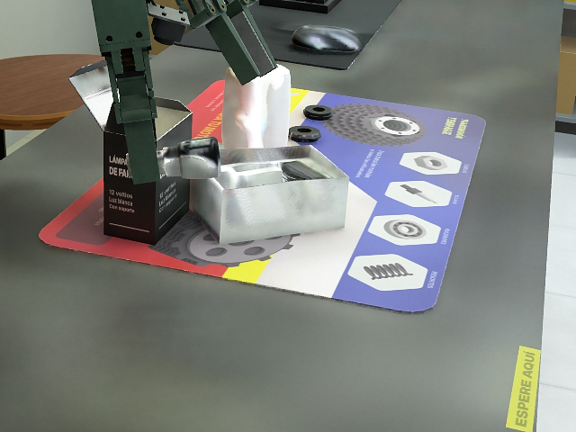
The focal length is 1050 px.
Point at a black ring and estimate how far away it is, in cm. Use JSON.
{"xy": [301, 134], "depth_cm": 130.7}
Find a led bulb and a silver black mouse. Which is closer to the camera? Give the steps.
Led bulb: pixel (197, 162), depth ≈ 90.6 cm
Silver black mouse: pixel (332, 38), depth ≈ 169.0 cm
Comparison: 90.6 < 169.0
Closer to the camera: led bulb
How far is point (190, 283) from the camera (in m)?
0.958
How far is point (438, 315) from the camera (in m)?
0.937
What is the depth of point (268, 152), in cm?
112.2
